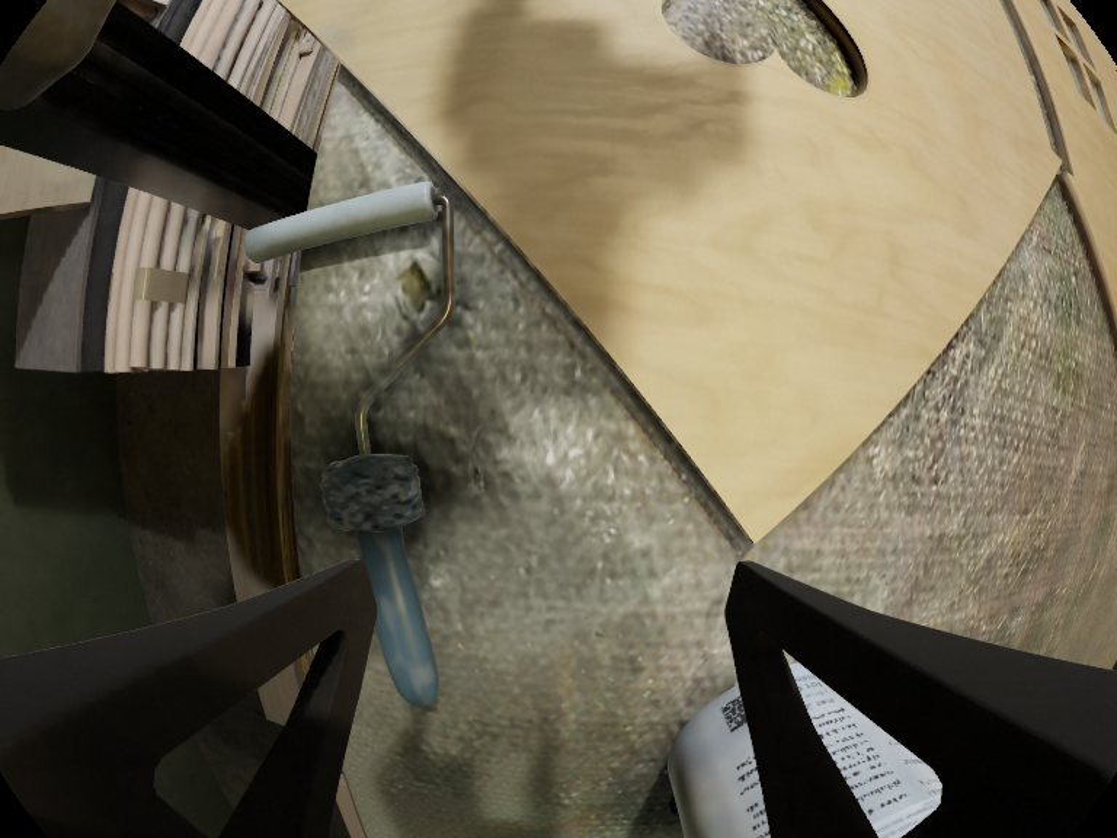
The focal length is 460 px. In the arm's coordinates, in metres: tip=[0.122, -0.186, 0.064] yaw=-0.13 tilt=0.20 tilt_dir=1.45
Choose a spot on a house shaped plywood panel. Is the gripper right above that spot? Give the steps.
House shaped plywood panel: at (610, 146)
Spot straight below the gripper: (555, 452)
Error right in the picture ≈ 0.026 m
Error up in the picture ≈ 0.149 m
Picture right, in the arm's axes = (cos(yaw), sin(yaw)) = (cos(-0.13), sin(-0.13)) = (0.992, -0.130)
Picture up, in the arm's axes = (-sin(yaw), cos(yaw)) = (0.130, 0.992)
Move = error right · picture right + error up · picture up = 0.026 · (0.992, -0.130) + 0.149 · (0.130, 0.992) = (0.045, 0.144) m
Target = tip + move = (0.122, -0.186) + (0.045, 0.144) = (0.167, -0.042) m
Distance to move = √(0.045² + 0.144²) = 0.151 m
Lined up (within 0.02 m)? 0.151 ≥ 0.02, so no
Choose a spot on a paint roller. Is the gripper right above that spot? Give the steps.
Paint roller: at (359, 501)
Spot straight below the gripper: (555, 452)
Error right in the picture ≈ -0.090 m
Error up in the picture ≈ -0.019 m
Picture right, in the arm's axes = (cos(yaw), sin(yaw)) = (cos(-0.13), sin(-0.13)) = (0.992, -0.130)
Picture up, in the arm's axes = (-sin(yaw), cos(yaw)) = (0.130, 0.992)
Move = error right · picture right + error up · picture up = -0.090 · (0.992, -0.130) + (-0.019) · (0.130, 0.992) = (-0.092, -0.007) m
Target = tip + move = (0.122, -0.186) + (-0.092, -0.007) = (0.030, -0.193) m
Distance to move = √((-0.092)² + (-0.007)²) = 0.092 m
Lined up (within 0.02 m)? 0.092 ≥ 0.02, so no
